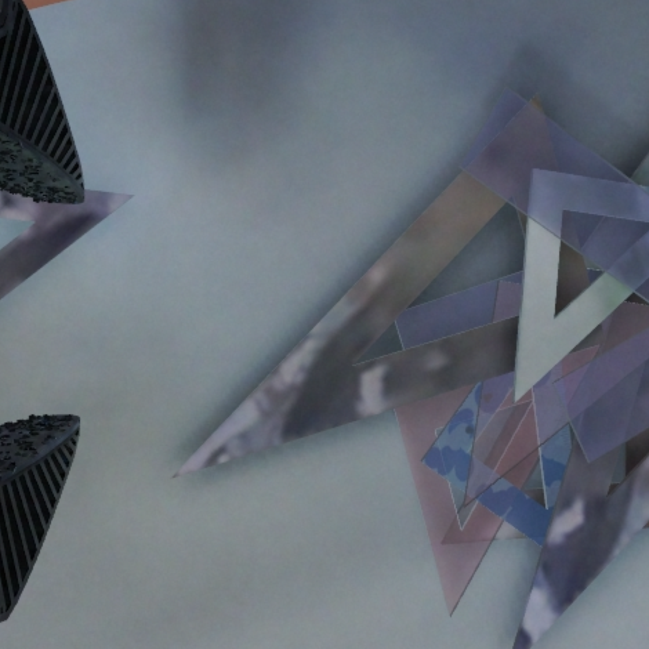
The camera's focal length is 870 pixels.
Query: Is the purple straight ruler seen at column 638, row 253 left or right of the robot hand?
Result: Right.
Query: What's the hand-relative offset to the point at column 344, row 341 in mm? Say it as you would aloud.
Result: Fifty-seven millimetres to the right, nine millimetres down and fifty-seven millimetres forward.
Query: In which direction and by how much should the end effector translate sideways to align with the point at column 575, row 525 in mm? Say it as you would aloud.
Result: One hundred twenty-six millimetres to the right.
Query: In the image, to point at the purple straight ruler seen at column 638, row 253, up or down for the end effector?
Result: Up.
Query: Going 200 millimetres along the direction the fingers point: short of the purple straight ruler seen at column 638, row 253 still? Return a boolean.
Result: False
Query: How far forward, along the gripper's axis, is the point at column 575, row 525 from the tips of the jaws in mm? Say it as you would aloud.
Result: Eighty-five millimetres.
